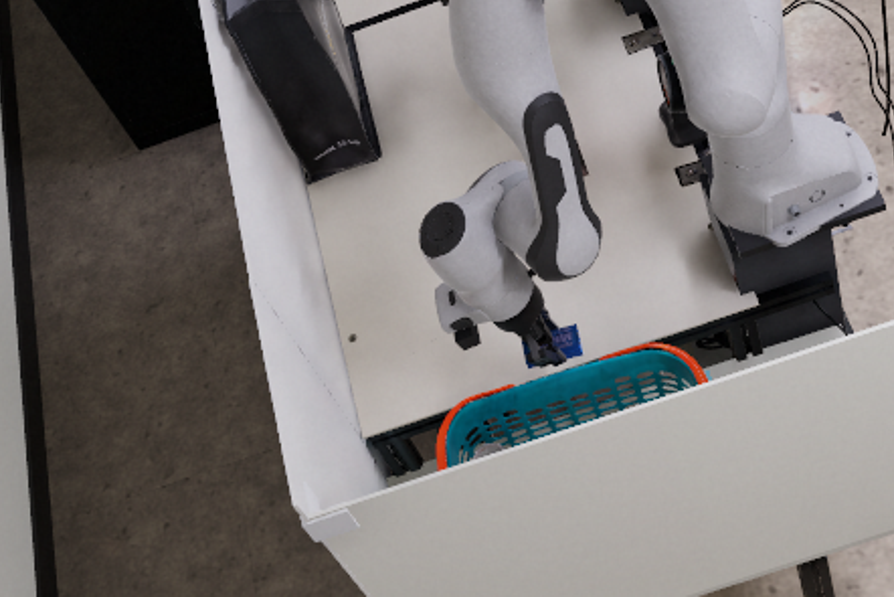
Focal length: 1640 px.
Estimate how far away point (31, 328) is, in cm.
368.1
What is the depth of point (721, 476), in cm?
199.5
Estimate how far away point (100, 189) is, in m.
3.893
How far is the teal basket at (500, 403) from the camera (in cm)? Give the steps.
Actual span ≈ 36.9 cm
Opposite edges: (437, 439), (691, 357)
Span in the image = √((691 − 437)² + (439 − 357)²) = 267 px
Distance = focal length × actual span ÷ span in the image = 1640 × 36.9 ÷ 267 = 226.7 cm
